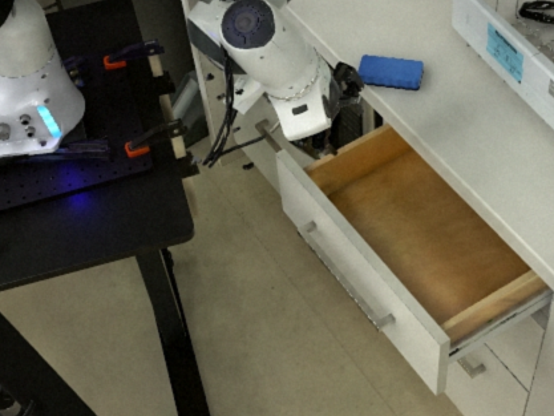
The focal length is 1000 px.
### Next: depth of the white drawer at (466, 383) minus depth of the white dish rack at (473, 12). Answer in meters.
0.40 m farther.

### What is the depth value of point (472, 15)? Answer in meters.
It's about 1.65 m away.

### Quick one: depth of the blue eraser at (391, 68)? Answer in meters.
It's 1.70 m away.

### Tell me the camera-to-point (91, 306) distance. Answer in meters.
The depth is 2.52 m.

